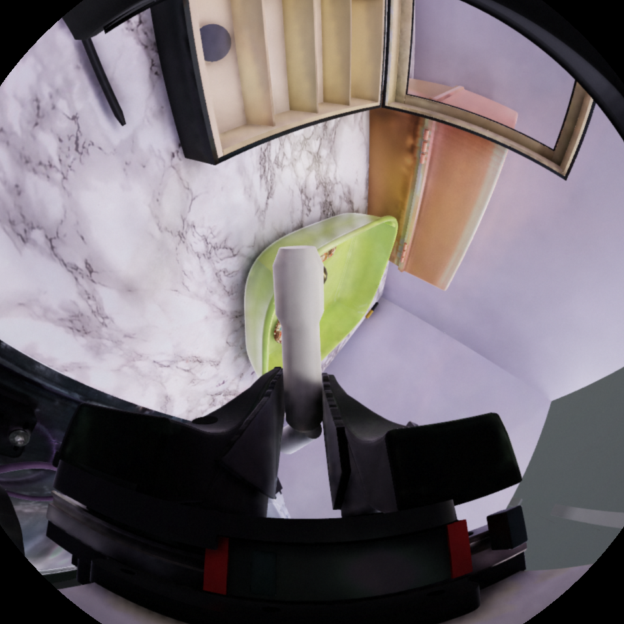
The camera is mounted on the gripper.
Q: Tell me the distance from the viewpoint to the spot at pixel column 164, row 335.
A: About 26.5 centimeters from the camera.
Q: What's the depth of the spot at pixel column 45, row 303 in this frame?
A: Around 13.1 centimeters.
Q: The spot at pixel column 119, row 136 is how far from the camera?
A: Roughly 12.2 centimeters.
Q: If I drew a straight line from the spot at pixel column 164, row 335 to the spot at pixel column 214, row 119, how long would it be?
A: Estimated: 22.7 centimeters.
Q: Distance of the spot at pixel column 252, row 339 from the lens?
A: Somewhere near 35.1 centimeters.
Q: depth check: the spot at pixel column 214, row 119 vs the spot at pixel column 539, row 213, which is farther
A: That's the spot at pixel column 539, row 213.
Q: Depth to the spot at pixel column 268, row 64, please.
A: 13.5 centimeters from the camera.
